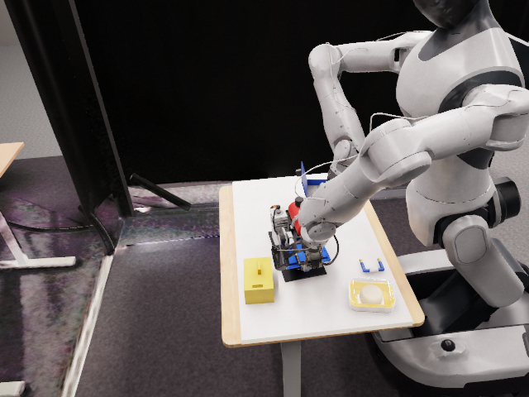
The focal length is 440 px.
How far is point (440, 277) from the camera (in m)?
1.824
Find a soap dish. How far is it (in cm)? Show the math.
Pixel: (362, 308)
Edge pixels: (349, 305), (392, 309)
Apparent size = √((392 - 349)² + (309 - 305)²) = 43 px
Actual size ≈ 12.3 cm
Distance = focal length × actual size / apparent size = 440 × 12.3 / 43 = 125.9 cm
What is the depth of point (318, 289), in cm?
137.3
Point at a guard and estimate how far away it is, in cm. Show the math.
Pixel: (258, 271)
Edge pixels: (256, 258), (259, 303)
Apparent size = √((259 - 256)² + (303 - 258)²) = 45 px
Actual size ≈ 14.6 cm
Distance = focal length × actual size / apparent size = 440 × 14.6 / 45 = 142.8 cm
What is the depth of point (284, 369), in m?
1.517
